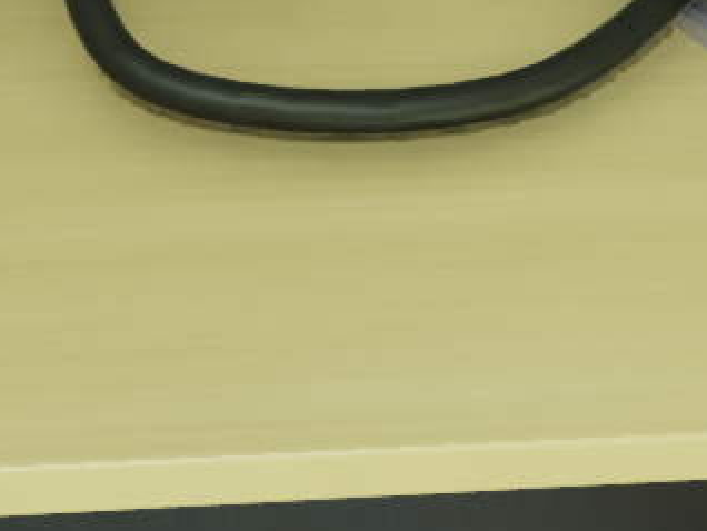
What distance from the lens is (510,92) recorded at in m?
0.587

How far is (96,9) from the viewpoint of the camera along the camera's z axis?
59.1cm

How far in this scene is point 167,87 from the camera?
1.906 ft

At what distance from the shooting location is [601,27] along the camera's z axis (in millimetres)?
604

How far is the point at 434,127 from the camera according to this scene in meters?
0.586

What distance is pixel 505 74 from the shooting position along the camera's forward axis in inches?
23.25
